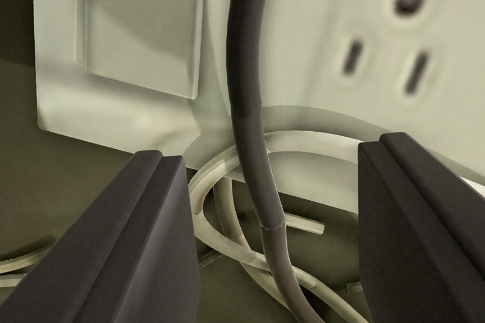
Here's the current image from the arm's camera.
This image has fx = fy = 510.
Depth of the dark gray cord from the viewer?
[A] 0.143 metres
[B] 0.204 metres
A
So if I just push forward from here, do I pass within 0.04 metres of the spot at pixel (x=63, y=33)?
[A] No
[B] Yes
A
how far is the spot at pixel (x=63, y=33) in front of gripper along the direction its pointing
[A] 0.078 metres
[B] 0.049 metres
B
What does the arm have to do, in the gripper's frame, to bring its fingertips to the spot at pixel (x=253, y=2)?
[A] left 0.003 metres, then up 0.029 metres, then forward 0.025 metres
[B] left 0.003 metres, then down 0.029 metres, then forward 0.025 metres
A
What's the z-distance of the spot at pixel (x=304, y=103) from the camera?
[A] 0.235 metres
[B] 0.112 metres
[C] 0.491 metres
B
What move in the plane normal to the approach direction makes the tool tip face the dark gray cord head-on?
[A] right 0.005 metres, then down 0.046 metres
[B] right 0.005 metres, then up 0.046 metres
A
